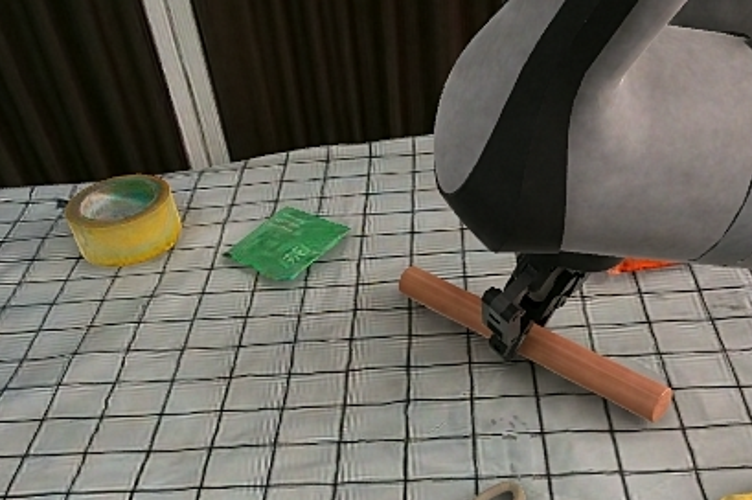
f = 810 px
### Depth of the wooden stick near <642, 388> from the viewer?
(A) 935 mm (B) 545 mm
(B) 545 mm

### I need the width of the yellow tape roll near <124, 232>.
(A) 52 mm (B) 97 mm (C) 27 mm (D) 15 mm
(B) 97 mm

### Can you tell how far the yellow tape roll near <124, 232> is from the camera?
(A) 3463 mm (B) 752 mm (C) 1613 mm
(B) 752 mm

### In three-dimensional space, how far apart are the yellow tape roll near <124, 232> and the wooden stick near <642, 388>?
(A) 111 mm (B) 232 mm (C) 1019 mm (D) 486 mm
(D) 486 mm

